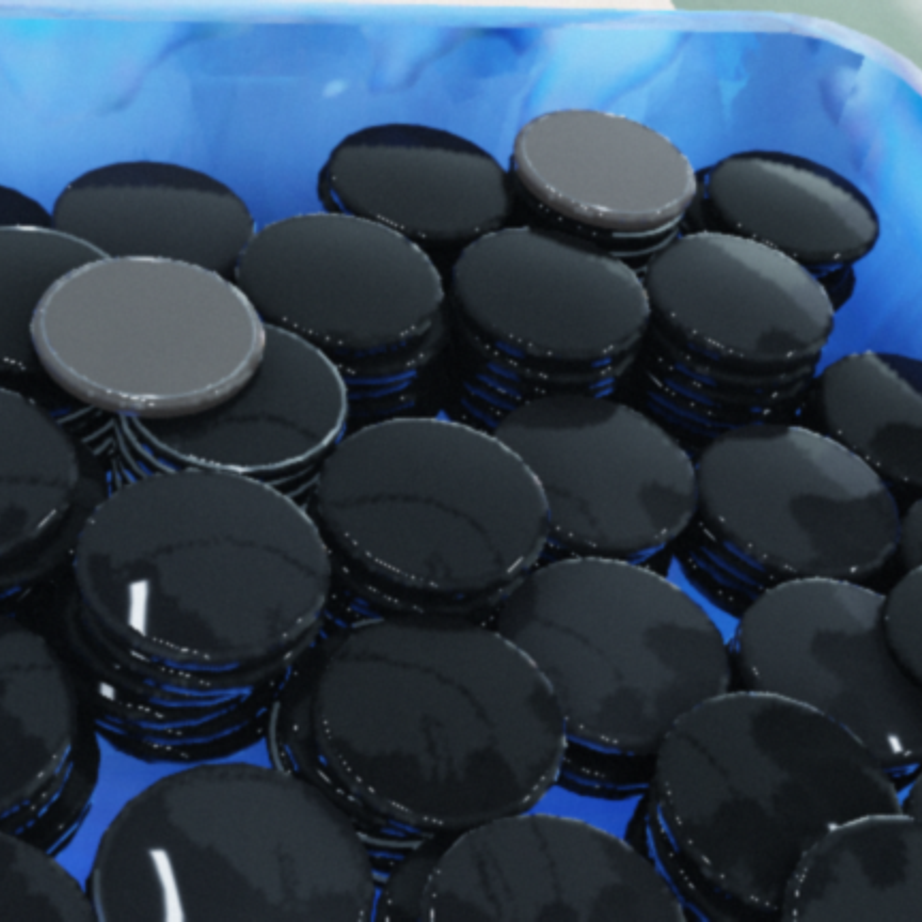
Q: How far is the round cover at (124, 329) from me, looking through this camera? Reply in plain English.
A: 256 mm or so.
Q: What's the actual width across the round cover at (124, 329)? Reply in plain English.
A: 37 mm wide.
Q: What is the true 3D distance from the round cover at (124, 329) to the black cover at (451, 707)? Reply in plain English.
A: My estimate is 82 mm.
